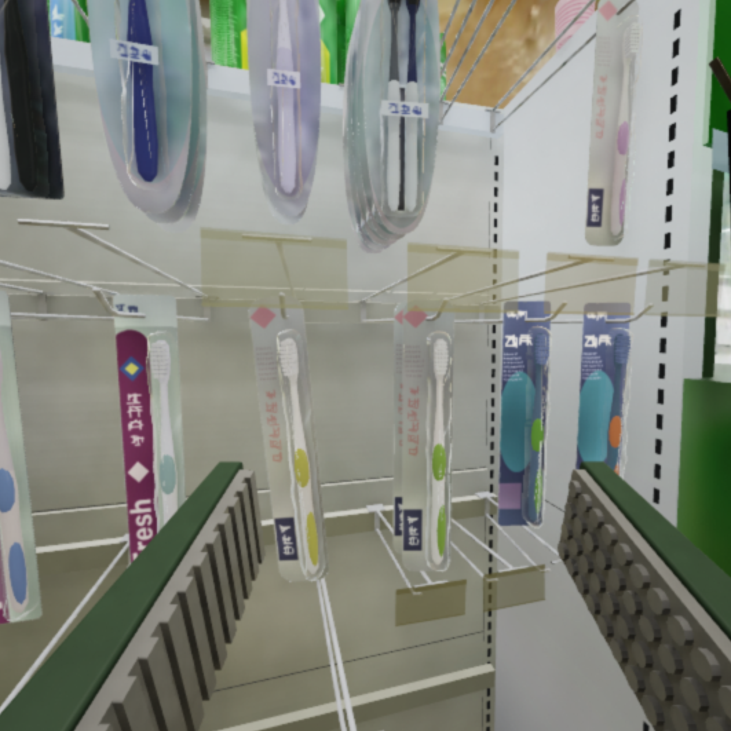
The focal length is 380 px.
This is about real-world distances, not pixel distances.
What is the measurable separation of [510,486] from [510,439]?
0.155 feet

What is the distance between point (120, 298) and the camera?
0.969ft

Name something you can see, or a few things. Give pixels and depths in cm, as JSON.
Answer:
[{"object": "clear pack", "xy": [289, 431], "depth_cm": 29.1}, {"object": "lilac single toothbrush pack", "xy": [278, 33], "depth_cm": 27.8}, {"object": "twin toothbrush pack", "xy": [413, 55], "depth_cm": 30.3}]

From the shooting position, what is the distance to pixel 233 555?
67mm

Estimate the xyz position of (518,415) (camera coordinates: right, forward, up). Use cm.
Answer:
(14.9, 35.7, -4.8)

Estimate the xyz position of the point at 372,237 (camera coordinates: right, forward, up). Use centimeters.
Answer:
(0.9, 37.7, 12.5)

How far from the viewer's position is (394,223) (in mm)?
330

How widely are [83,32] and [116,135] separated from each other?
496 millimetres

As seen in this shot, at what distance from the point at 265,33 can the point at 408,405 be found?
30.4 cm

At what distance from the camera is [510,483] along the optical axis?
365mm

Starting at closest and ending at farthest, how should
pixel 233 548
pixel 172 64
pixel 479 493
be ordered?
pixel 233 548, pixel 172 64, pixel 479 493

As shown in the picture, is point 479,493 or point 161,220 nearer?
point 161,220

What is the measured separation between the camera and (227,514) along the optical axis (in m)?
0.066

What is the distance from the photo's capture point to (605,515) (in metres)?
0.063

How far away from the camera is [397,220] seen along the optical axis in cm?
33.0

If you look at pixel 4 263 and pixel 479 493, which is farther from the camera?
pixel 479 493

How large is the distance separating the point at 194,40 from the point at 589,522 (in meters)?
0.399

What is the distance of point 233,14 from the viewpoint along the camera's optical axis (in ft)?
1.992
